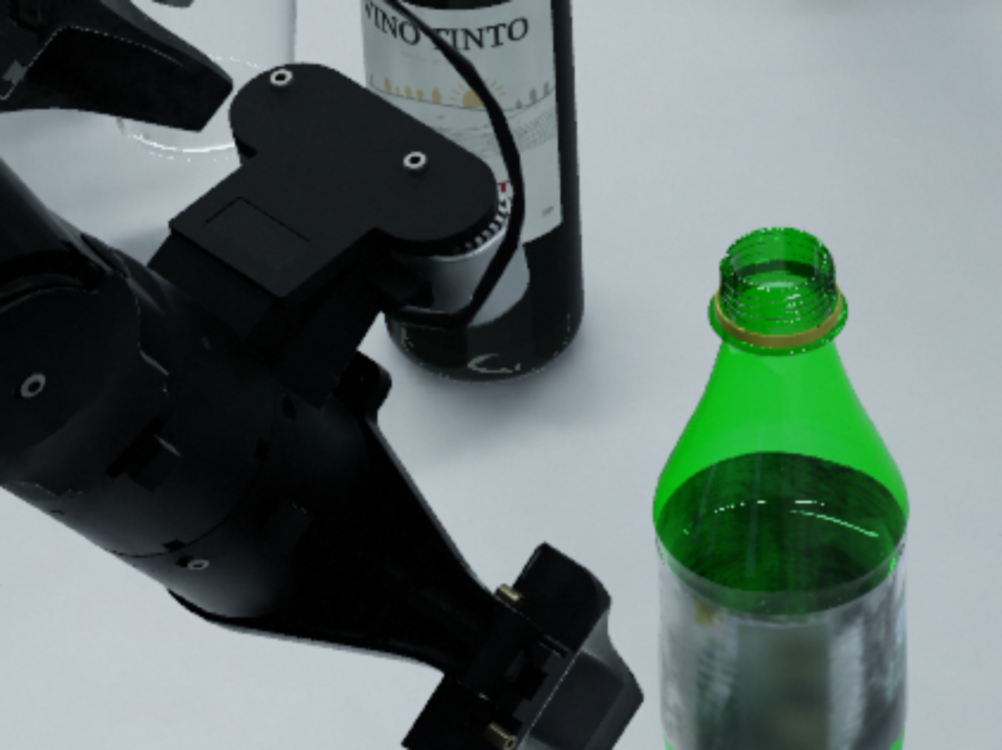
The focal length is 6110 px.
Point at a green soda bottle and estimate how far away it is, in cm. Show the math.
Location: (827, 715)
Edges: (658, 644), (906, 644)
Size in the image = 906 - 658 = 248 px
Real size ≈ 6.2 cm
Depth = focal length × real size / size in the image = 6110 × 6.2 / 248 = 152.8 cm
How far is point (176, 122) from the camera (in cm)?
186.6
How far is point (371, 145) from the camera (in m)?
1.361
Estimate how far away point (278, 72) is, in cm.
137.9
